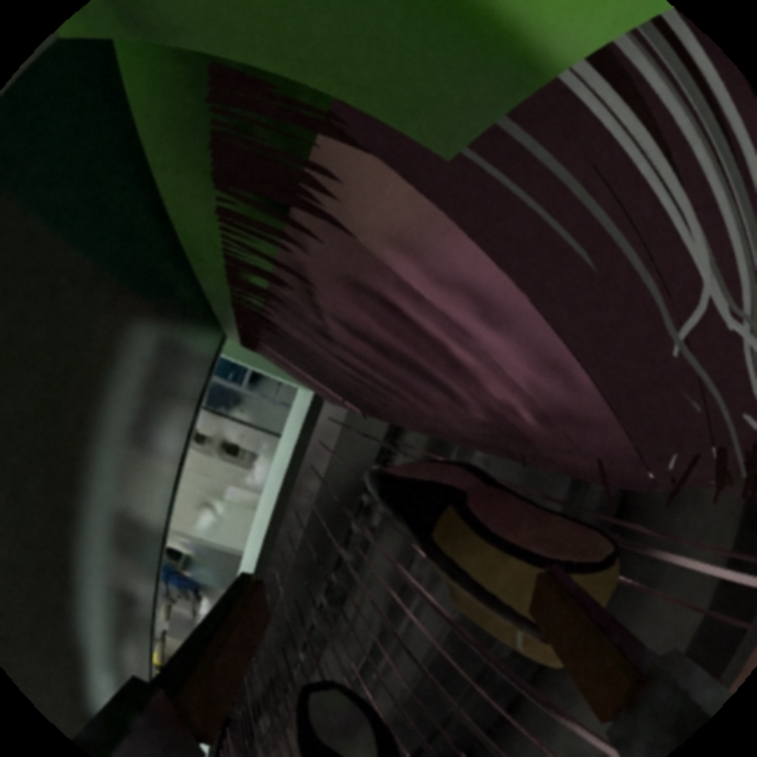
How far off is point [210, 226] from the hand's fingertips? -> 16.6 centimetres.
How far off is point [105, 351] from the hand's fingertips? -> 17.7 centimetres.
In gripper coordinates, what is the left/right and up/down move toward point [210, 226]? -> Left 8.5 centimetres / up 13.2 centimetres.
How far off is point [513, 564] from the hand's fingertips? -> 9.6 centimetres.
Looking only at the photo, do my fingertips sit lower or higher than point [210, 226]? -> Lower.
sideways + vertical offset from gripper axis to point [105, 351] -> Left 14.9 centimetres / up 7.5 centimetres.
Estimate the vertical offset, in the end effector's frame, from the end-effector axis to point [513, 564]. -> Down 3.3 centimetres.
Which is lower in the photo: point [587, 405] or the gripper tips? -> The gripper tips.
